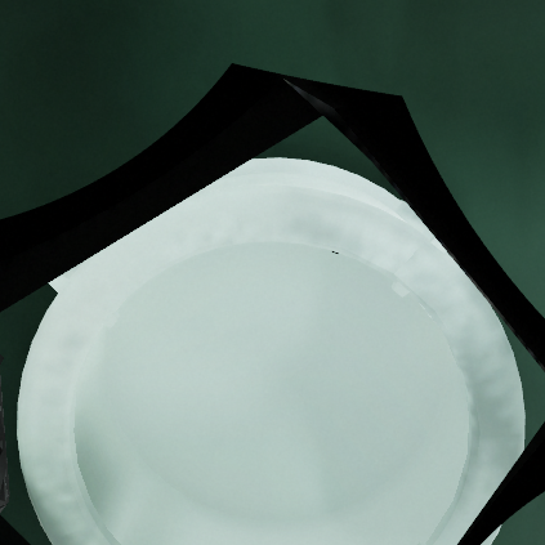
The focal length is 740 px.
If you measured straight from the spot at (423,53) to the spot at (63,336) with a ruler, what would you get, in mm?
74
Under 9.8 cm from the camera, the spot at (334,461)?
no
